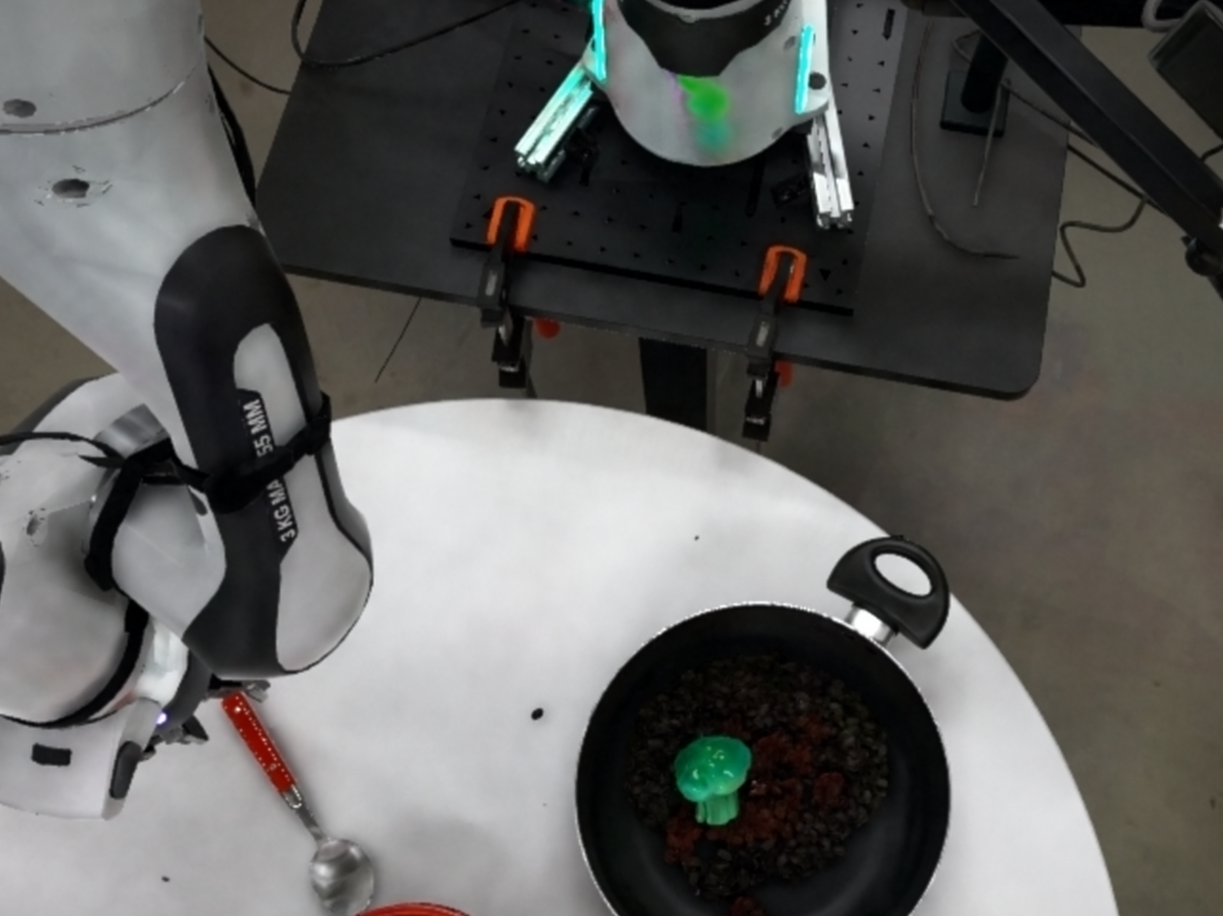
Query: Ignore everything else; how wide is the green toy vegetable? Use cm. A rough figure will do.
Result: about 4 cm
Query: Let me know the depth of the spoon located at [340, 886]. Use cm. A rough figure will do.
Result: about 89 cm
